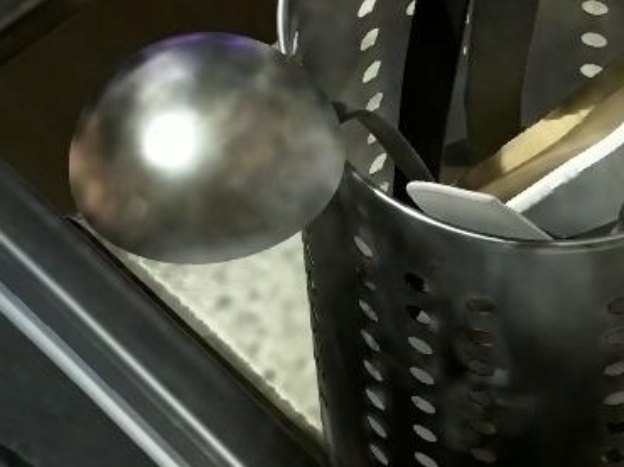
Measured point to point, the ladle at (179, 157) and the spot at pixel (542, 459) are 6 inches apart.
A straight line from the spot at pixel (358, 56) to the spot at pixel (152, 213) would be 6 inches long.
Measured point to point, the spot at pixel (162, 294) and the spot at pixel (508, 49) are 7 inches apart.
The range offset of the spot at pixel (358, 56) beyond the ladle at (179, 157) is 5 inches.
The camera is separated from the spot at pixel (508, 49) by 34 inches.
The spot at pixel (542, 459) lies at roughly 35 inches from the camera.
